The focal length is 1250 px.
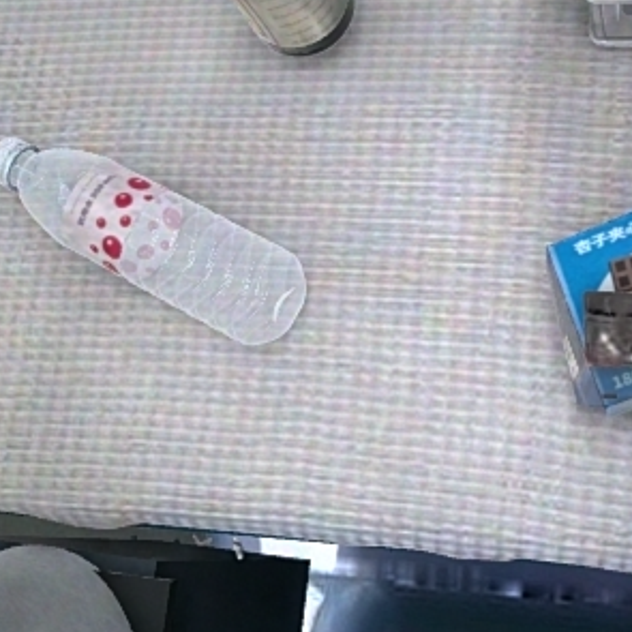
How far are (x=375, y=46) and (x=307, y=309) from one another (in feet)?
0.57

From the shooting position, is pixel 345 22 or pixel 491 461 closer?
pixel 491 461

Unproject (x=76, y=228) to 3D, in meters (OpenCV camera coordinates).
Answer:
(-0.143, -0.053, 0.752)

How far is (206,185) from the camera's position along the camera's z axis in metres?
0.80

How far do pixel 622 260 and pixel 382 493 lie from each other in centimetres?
19.3

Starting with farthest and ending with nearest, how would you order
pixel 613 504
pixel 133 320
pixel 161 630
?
pixel 133 320, pixel 161 630, pixel 613 504

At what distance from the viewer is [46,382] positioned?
31.53 inches

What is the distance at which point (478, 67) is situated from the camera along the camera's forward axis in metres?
0.76

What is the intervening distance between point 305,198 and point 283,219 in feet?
0.06

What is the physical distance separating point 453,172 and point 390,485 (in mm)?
190

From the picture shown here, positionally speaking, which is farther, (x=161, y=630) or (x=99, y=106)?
(x=99, y=106)

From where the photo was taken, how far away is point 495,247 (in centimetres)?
73.6

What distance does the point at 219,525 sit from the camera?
0.75 meters

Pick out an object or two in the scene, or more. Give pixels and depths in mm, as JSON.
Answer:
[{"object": "clear plastic water bottle", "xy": [181, 260], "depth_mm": 723}, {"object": "dark bottle", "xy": [301, 11], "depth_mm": 727}, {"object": "small brown packet", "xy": [628, 354], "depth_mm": 650}]

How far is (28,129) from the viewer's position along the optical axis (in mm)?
839

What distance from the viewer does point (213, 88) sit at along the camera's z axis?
80.7 cm

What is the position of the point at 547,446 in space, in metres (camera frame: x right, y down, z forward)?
(0.131, 0.074, 0.707)

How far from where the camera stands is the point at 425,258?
74.7 cm
